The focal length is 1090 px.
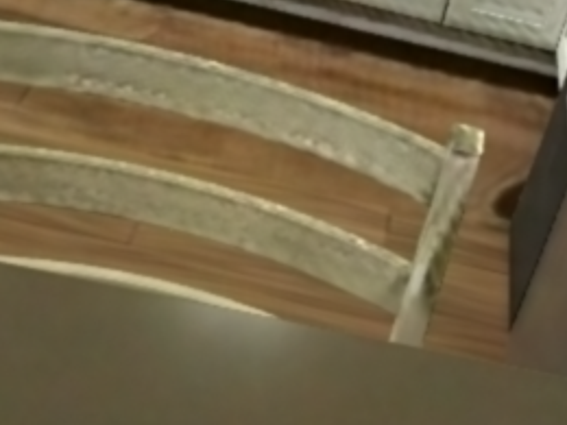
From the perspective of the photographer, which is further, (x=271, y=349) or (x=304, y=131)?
(x=304, y=131)

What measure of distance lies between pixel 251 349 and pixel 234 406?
4.0 cm

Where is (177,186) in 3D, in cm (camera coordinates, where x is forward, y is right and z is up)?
(82.8, -7.7, 2.0)

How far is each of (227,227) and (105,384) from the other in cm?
27.5

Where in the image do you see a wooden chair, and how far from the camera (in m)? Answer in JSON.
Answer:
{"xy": [395, 290], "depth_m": 0.802}

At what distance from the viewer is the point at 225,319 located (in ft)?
2.04

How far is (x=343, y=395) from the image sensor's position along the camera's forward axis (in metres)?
0.59

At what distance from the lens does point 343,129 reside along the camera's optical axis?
769 millimetres

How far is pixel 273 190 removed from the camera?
217.4cm

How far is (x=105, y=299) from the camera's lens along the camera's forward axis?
2.033 feet

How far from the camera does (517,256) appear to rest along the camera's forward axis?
6.659ft

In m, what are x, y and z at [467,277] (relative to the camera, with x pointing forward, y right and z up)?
(2.065, 0.350, -0.125)

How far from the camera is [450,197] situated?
739 mm

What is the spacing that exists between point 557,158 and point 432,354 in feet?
4.33

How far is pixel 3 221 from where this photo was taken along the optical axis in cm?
199.5

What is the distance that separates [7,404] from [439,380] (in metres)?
0.22

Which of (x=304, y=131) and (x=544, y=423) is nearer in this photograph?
(x=544, y=423)
